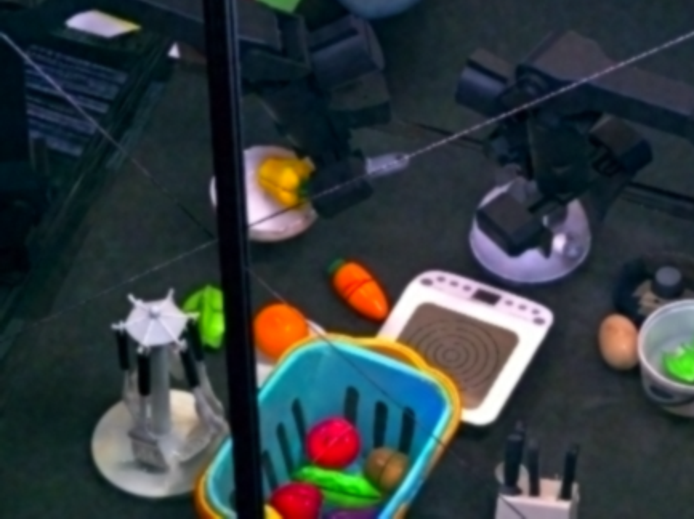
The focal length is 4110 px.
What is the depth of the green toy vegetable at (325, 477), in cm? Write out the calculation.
Real span: about 7.9 cm
Edge pixels: (298, 471), (376, 490)
Span in pixels = sqrt((376 - 298)^2 + (490 - 471)^2) = 80 px
Distance from the camera = focal length * real span / span in pixels = 4110 * 7.9 / 80 = 405.9 cm
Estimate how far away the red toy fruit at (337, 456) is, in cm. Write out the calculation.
Real span: about 4.7 cm
Edge pixels: (324, 470), (358, 436)
Span in pixels = sqrt((358 - 324)^2 + (470 - 436)^2) = 48 px
Distance from the camera = focal length * real span / span in pixels = 4110 * 4.7 / 48 = 402.4 cm
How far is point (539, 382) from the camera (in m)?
4.157
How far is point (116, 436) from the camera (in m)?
4.085
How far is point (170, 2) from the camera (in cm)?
399.6
